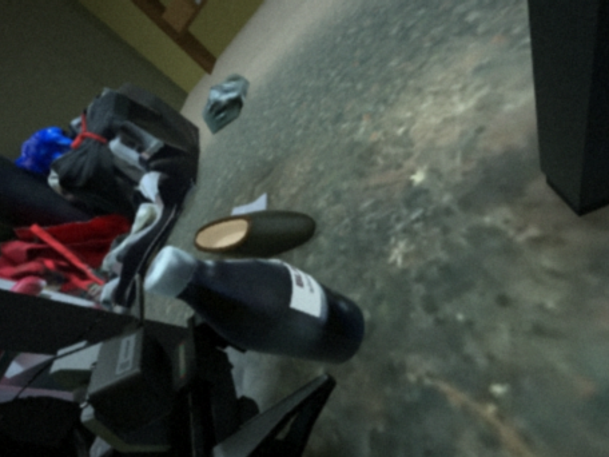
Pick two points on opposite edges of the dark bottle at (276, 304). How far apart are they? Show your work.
True size ≈ 6.6 cm
Edges: (253, 351), (295, 267)
Apparent size = √((295 − 253)² + (351 − 267)²) = 94 px
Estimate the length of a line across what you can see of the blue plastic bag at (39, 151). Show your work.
True size ≈ 16.7 cm
Edges: (22, 167), (62, 132)
Apparent size = √((62 − 22)² + (167 − 132)²) = 53 px
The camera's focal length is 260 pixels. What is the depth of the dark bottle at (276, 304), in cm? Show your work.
Depth = focal length × true size / apparent size = 260 × 6.6 / 94 = 18.3 cm
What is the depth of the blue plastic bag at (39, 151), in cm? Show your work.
Depth = focal length × true size / apparent size = 260 × 16.7 / 53 = 81.9 cm
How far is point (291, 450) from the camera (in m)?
0.174
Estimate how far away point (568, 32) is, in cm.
10.3
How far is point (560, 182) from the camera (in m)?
0.178
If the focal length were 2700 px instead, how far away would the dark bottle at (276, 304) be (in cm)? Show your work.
Depth = focal length × true size / apparent size = 2700 × 6.6 / 94 = 189.6 cm
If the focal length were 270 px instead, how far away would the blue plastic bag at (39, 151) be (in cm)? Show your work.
Depth = focal length × true size / apparent size = 270 × 16.7 / 53 = 85.1 cm
